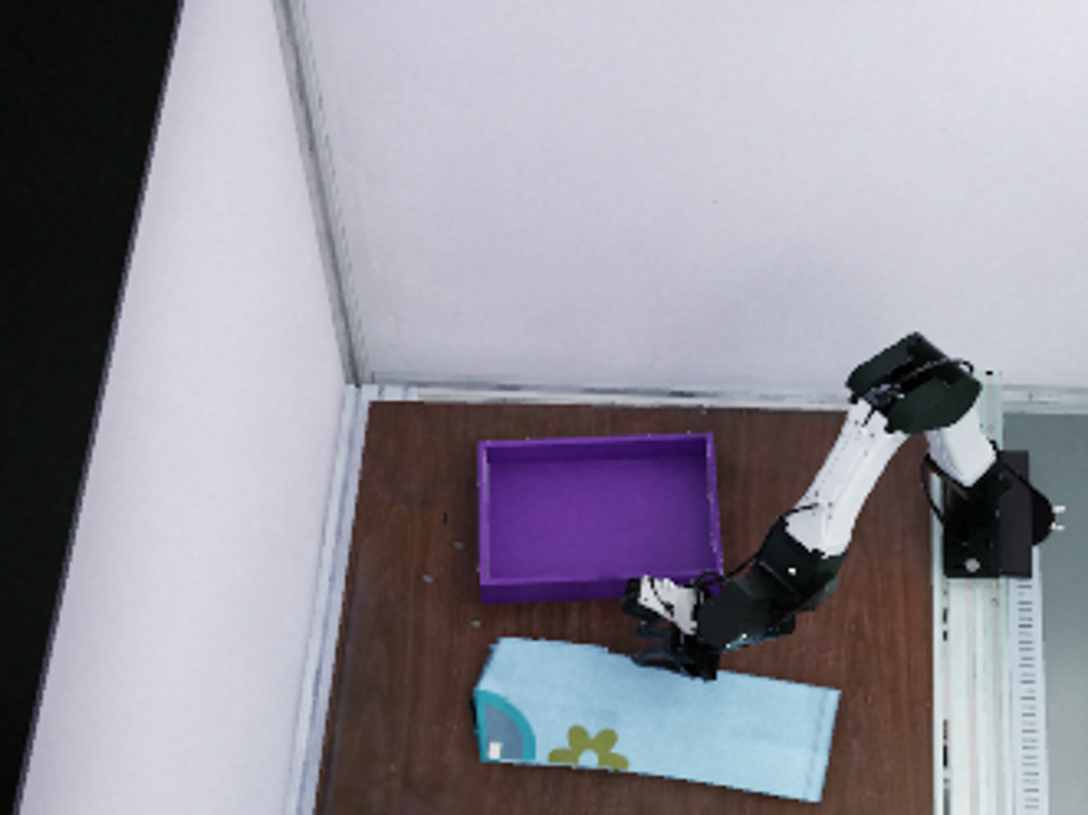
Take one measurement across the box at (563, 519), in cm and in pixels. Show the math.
Real span ≈ 29.3 cm
Opposite edges: (479, 523), (719, 513)
Span in pixels = sqrt((719 - 479)^2 + (523 - 513)^2) = 240 px
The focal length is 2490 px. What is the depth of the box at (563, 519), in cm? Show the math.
Distance = focal length * real span / span in pixels = 2490 * 29.3 / 240 = 304.0 cm
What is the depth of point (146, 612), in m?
2.158
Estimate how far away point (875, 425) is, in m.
2.642
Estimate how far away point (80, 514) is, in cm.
193.2
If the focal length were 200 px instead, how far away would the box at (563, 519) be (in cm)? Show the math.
Distance = focal length * real span / span in pixels = 200 * 29.3 / 240 = 24.4 cm
